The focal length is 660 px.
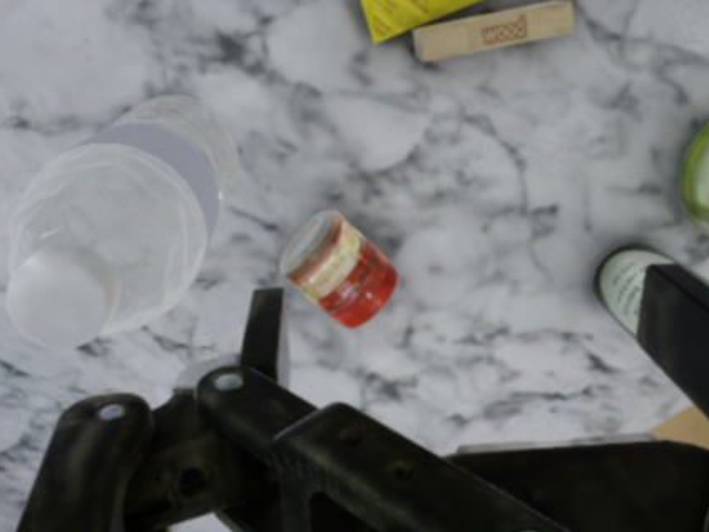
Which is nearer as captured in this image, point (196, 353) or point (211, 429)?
point (211, 429)

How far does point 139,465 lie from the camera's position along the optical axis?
10.2 centimetres

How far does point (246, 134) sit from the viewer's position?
35.5cm

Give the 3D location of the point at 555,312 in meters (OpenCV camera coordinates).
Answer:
(0.124, 0.028, 0.409)

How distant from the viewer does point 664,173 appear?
0.382 metres

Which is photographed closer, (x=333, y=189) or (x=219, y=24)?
(x=219, y=24)

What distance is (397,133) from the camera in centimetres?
36.1

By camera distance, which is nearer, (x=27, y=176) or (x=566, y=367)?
(x=27, y=176)

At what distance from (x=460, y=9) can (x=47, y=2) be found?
207 millimetres

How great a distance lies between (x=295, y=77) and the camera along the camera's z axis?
0.346 m

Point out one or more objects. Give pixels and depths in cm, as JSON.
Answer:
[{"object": "wooden block", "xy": [423, 39], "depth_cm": 32.0}, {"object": "yellow packet", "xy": [385, 24], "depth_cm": 33.3}, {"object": "clear plastic water bottle", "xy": [137, 201], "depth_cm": 19.8}, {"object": "small jar", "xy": [336, 270], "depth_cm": 34.0}]

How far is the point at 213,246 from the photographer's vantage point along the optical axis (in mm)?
376

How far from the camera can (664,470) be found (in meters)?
0.090

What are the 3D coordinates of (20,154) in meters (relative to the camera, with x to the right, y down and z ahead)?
(-0.179, -0.060, 0.349)

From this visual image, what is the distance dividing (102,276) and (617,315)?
0.290m

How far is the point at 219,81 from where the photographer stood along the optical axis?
344 mm

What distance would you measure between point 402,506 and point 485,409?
0.370 metres
